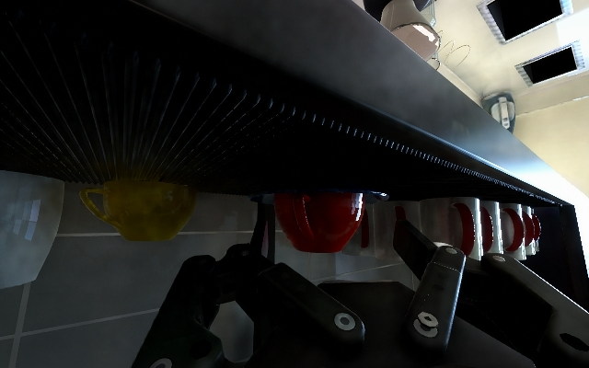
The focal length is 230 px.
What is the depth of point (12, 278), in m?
0.20
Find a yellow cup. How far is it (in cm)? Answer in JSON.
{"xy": [128, 204], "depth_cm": 22.9}
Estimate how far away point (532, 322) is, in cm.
9.0
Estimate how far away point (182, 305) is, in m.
0.08
